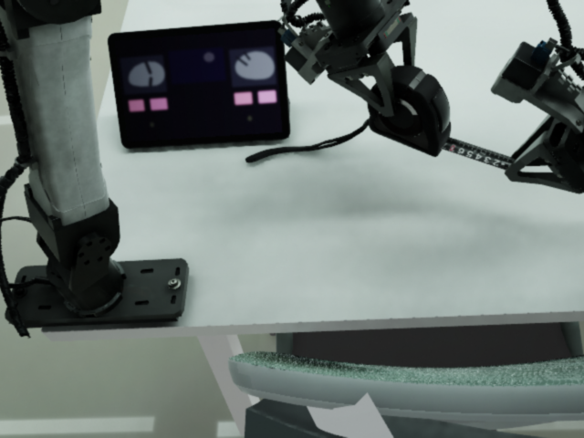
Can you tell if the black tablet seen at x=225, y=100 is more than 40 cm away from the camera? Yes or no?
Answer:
Yes
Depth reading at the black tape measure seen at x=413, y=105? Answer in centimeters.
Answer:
~64.6 cm
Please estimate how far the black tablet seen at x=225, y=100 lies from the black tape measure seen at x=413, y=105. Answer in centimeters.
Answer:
~26.4 cm
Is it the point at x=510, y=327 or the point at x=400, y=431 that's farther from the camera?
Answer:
The point at x=510, y=327
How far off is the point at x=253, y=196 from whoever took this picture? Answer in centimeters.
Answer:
~76.1 cm
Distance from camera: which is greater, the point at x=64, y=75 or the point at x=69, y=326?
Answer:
The point at x=69, y=326
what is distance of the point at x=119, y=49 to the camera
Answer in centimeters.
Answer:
~79.2 cm
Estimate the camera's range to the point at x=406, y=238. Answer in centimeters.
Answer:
~70.2 cm
